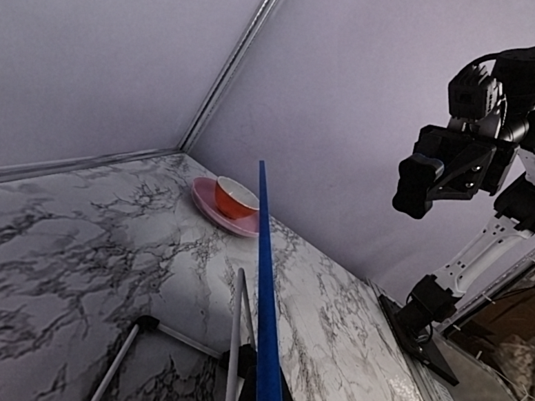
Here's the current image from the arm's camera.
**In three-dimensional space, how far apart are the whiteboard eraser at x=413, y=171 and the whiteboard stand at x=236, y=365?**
26.6 centimetres

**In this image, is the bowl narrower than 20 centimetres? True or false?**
true

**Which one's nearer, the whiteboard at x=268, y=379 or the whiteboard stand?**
the whiteboard

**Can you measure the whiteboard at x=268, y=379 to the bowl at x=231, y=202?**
51.2 centimetres

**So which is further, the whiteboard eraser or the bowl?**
the bowl

